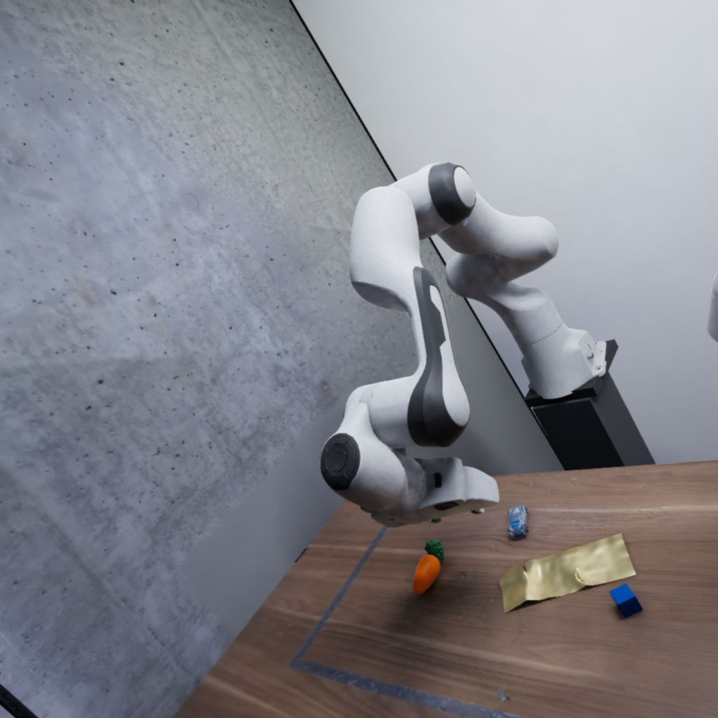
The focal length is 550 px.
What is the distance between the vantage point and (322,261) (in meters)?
1.56

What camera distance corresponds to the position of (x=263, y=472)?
128.5cm

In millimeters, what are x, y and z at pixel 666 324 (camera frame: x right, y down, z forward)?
(931, -105, 1657)

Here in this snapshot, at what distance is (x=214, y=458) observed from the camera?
1.21 metres

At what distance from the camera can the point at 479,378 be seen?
1.95 metres

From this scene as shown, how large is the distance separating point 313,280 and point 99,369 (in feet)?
2.07

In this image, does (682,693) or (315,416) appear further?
(315,416)

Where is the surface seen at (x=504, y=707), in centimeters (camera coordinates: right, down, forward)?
(18.3, 44.0, 69.0)

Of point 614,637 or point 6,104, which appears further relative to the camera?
point 6,104

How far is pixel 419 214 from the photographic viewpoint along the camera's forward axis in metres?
0.90

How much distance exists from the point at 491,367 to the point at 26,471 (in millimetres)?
1508

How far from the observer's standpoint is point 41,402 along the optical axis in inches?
39.76

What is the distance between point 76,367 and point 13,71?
0.62 meters

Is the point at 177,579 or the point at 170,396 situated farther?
the point at 170,396

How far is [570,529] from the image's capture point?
0.89 m

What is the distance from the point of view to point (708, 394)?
171.0 cm

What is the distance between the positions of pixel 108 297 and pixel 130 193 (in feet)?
0.84
